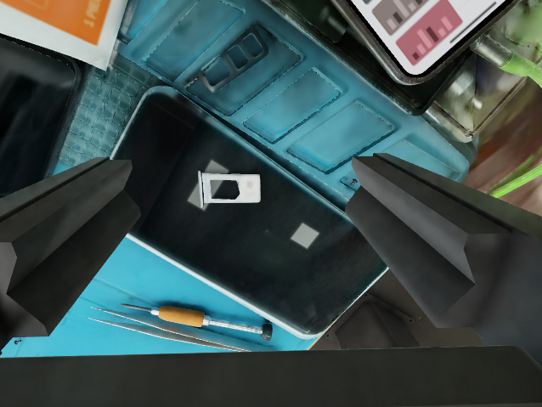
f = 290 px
1. Give the lateral move that would center the gripper on the black phone near [274, 276]. In centimeters, please.
It comes to 2 cm to the right.
2. Along the approach axis only, how far from the fingertips to pixel [121, 251]? In centimeters, please.
Pixel [121, 251]: 4 cm.
3. In the direction the gripper is pointing, how far off is the black phone near [274, 276]? In centimeters, please.
3 cm from the fingertips.
4. Give the straight-line distance between the silver tweezers near [180, 332] and the tool tip. In centimeters, please.
I'd put it at 13 cm.
5. Determine, in the wrist camera frame, whether the TCP must shift up or down to point straight at the black phone near [274, 276].
Direction: down.
6. Do you need to move left to be aligned with the orange handled screwdriver near [199, 316]? Answer yes or no.
Yes
7. To grab the green cable near [499, 57], do I steer left or right?
right
